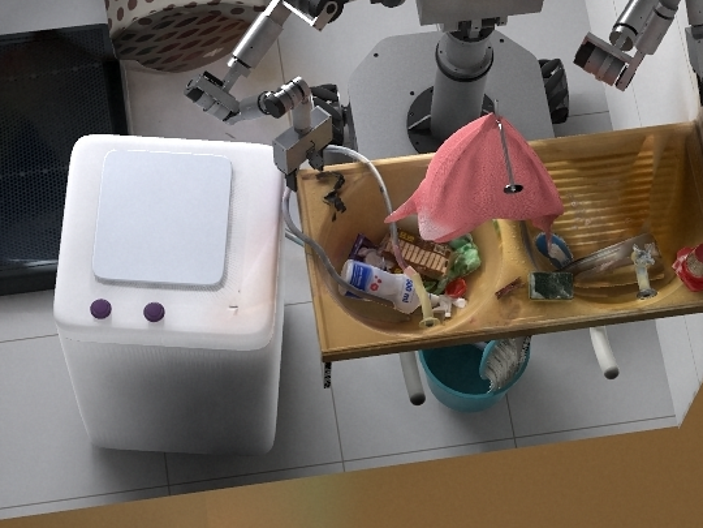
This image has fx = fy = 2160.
range pixel 120,261 to the white bottle at 382,279: 0.6 metres.
the green plastic bag at 461,253 distance to camera: 5.1 metres.
straight-line distance the green plastic bag at 461,253 to the red pleated filter at 699,274: 0.6 metres.
the hose at 322,252 observed depth: 5.0 metres.
measured distance the hose at 322,252 to the pink towel at 460,201: 0.5 metres.
the red pleated filter at 699,274 depth from viewpoint: 4.9 metres.
the pink towel at 460,201 camera distance: 4.5 metres.
estimated depth of the white bottle at 382,279: 5.0 metres.
